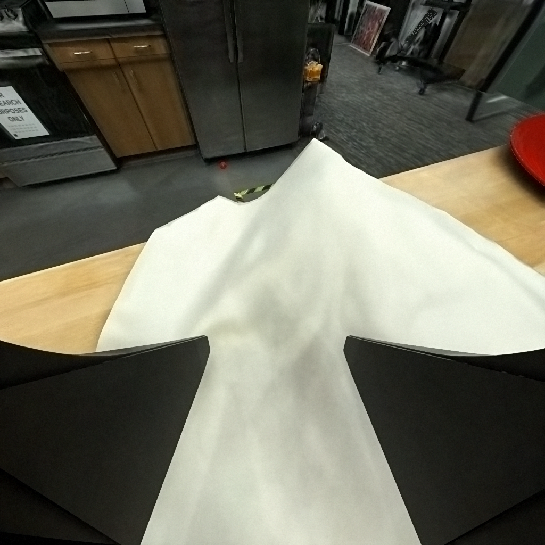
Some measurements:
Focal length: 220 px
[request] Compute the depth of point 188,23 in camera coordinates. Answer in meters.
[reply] Its depth is about 1.278 meters.
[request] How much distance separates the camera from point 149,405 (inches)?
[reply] Looks like 2.5 inches.
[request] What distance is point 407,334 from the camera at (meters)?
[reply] I'd estimate 0.135 meters.
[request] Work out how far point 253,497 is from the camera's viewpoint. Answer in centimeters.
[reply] 11.2 centimeters or so.
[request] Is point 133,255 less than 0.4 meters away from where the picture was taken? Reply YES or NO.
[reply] YES
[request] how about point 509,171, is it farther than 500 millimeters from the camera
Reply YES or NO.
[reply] NO
